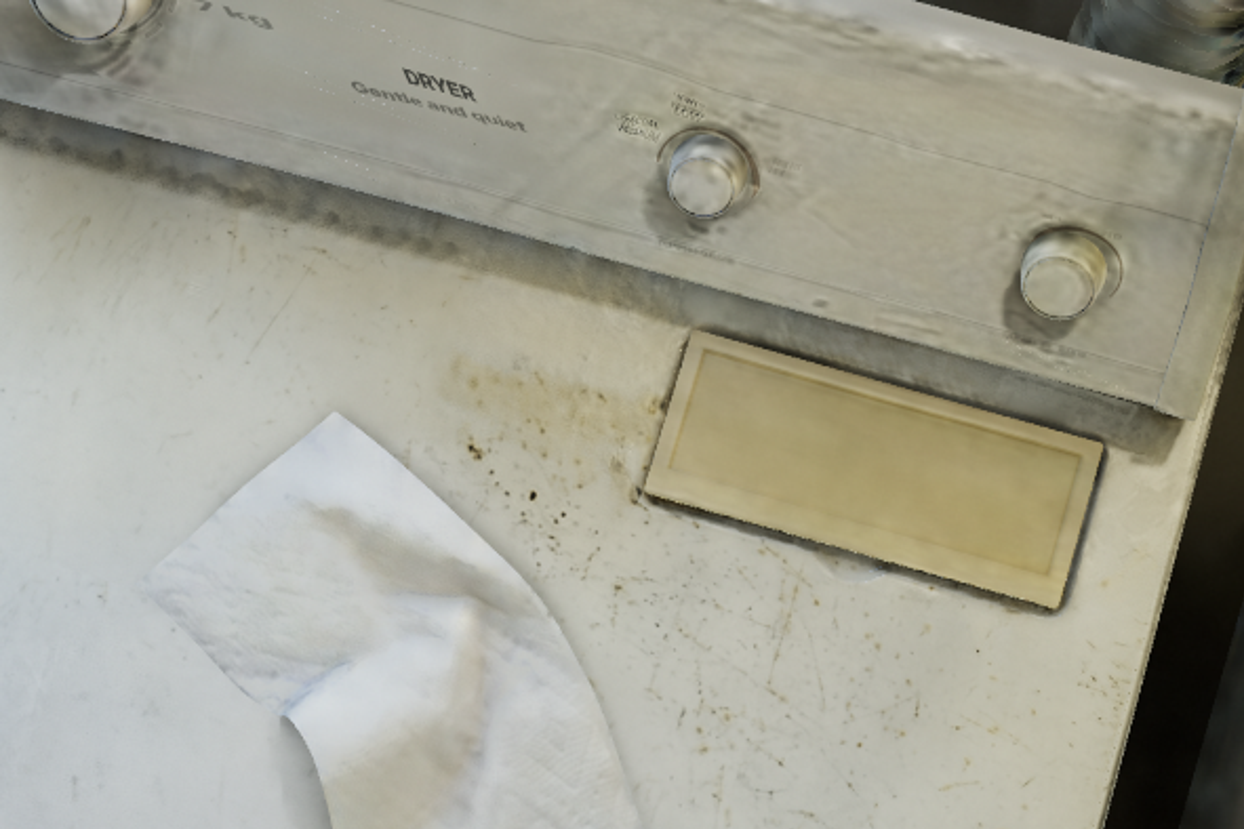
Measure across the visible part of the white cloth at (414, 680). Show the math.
Real size ≈ 13.9 cm
Endpoints: (311, 751), (538, 597)
Size in pixels = √((538 − 311)² + (751 − 597)²) = 274 px
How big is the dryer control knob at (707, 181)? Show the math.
Real size ≈ 4.1 cm
Endpoints: (707, 134), (707, 218)
Size in pixels = 218 − 134 = 84 px
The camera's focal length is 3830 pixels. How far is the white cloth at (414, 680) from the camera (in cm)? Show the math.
Depth = focal length × real size / size in pixels = 3830 × 13.9 / 274 = 194.3 cm
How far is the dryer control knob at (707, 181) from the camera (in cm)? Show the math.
Depth = focal length × real size / size in pixels = 3830 × 4.1 / 84 = 186.9 cm
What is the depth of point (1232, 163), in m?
1.83
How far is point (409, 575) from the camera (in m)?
1.95
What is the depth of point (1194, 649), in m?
2.89
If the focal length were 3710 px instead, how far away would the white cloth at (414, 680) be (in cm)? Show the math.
Depth = focal length × real size / size in pixels = 3710 × 13.9 / 274 = 188.2 cm
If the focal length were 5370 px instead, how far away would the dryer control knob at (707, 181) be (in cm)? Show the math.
Depth = focal length × real size / size in pixels = 5370 × 4.1 / 84 = 262.1 cm
